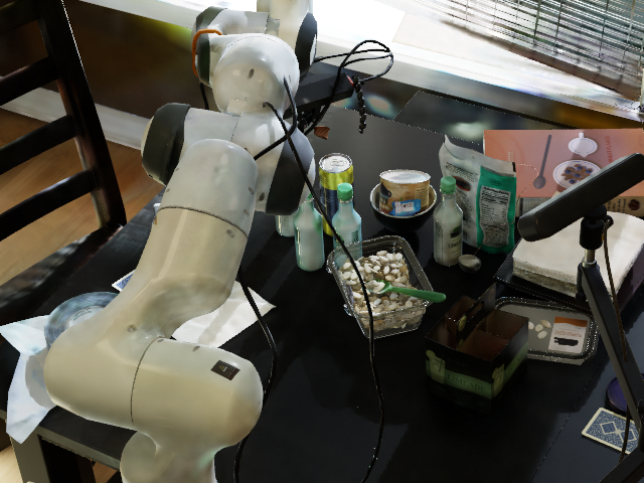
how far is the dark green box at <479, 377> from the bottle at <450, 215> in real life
1 ft

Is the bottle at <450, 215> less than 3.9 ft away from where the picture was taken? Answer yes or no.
no

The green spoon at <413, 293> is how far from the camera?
7 ft

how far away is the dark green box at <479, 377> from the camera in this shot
7 ft

